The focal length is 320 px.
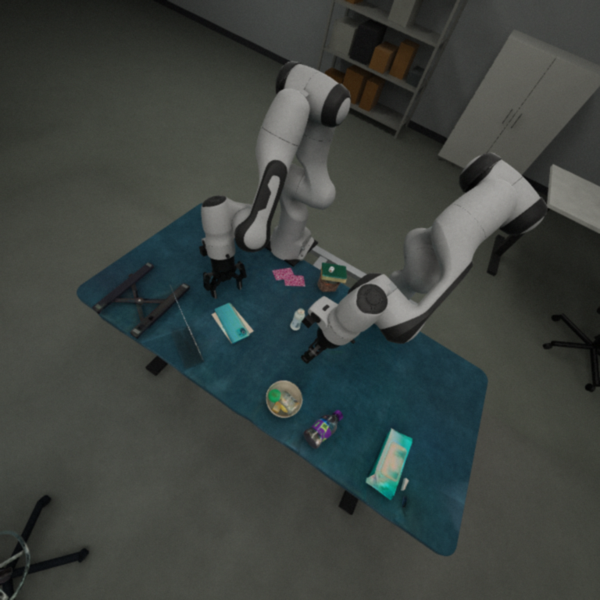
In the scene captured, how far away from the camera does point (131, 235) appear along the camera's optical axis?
2201mm

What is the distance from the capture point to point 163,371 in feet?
5.661

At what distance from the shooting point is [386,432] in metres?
1.058

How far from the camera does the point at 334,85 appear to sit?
0.818 m

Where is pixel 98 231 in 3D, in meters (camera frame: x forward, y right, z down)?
(2.159, -1.368, -0.463)

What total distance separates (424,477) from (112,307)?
3.851ft

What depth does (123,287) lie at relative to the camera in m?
1.139

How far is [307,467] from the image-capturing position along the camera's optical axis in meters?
1.607

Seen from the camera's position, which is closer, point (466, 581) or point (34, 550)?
point (34, 550)

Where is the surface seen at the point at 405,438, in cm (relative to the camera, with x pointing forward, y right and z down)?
(101.5, 33.5, 44.2)

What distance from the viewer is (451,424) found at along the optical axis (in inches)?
44.24

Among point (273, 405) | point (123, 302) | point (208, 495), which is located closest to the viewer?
point (273, 405)

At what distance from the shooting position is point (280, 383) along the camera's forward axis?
103.3 cm

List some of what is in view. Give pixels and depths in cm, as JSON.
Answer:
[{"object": "folding laptop stand", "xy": [161, 308], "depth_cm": 112.3}, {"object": "purple-capped drink bottle", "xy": [323, 427], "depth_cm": 96.5}, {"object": "light blue smartphone", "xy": [228, 314], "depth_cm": 117.1}, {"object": "clear stand", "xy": [188, 345], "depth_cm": 107.9}, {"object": "green sponge", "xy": [339, 276], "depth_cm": 126.7}]

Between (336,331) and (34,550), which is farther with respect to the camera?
(34,550)

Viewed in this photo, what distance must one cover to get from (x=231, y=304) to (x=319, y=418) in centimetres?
52.4

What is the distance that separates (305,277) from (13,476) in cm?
149.4

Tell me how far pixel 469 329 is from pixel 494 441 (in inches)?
31.18
